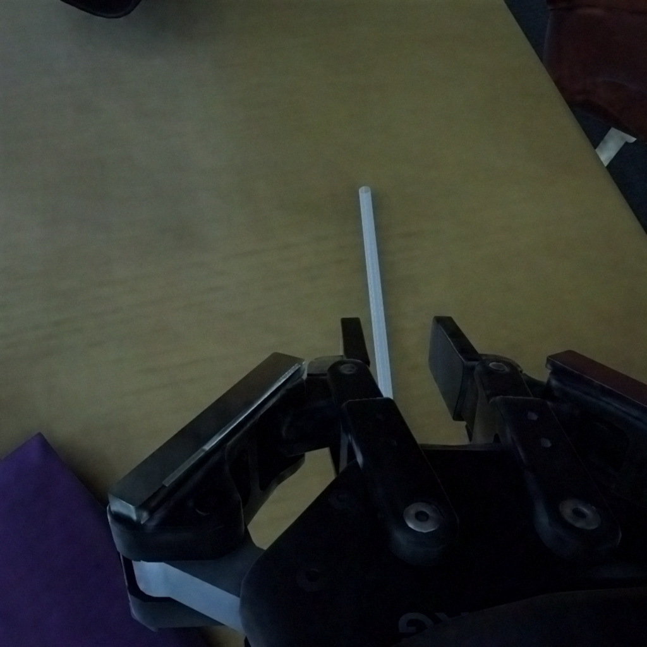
### What's the z-distance of the point at (639, 267) from the camera in centimeters?
24.5

### What's the z-distance of the white straw at (373, 295) from the camera in centimeters?
22.8

### What's the z-distance of the point at (155, 600) from the camera in centimeters?
8.5

### What's the z-distance of the point at (18, 491) from the camera in centimeters?
18.4

### What's the z-distance of the point at (19, 66) from the camera in centimeters?
29.5

### What's the z-distance of the point at (404, 66) from the camera in centimeters?
30.1

### If you measured from the camera, would the point at (637, 568) or the point at (133, 176) be closer?
point at (637, 568)

### What is the Euclidean distance between the point at (639, 267) and the white straw at (373, 295) in centimeters?
14.6

